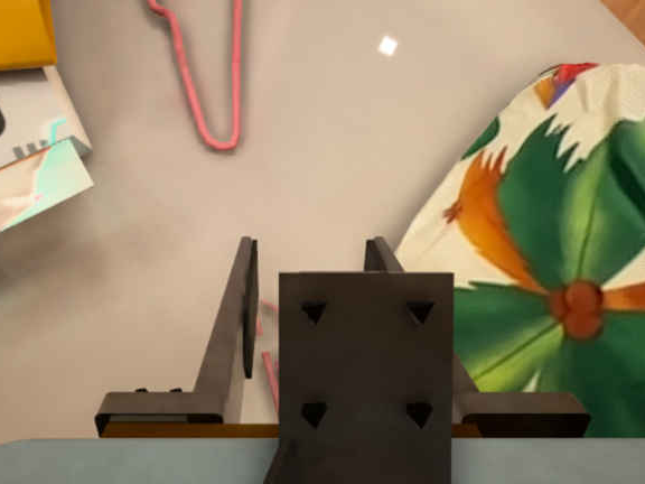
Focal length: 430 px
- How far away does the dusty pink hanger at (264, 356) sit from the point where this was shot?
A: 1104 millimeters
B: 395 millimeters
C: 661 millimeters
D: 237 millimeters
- D
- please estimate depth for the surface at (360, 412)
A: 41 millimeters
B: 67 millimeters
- B
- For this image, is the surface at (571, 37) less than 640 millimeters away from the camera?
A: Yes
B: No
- A
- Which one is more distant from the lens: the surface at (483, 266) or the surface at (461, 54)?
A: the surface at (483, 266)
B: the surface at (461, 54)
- B
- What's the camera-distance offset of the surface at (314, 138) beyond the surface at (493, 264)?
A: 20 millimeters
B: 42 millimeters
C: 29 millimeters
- B
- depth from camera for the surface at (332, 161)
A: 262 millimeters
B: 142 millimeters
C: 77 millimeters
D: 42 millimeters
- A
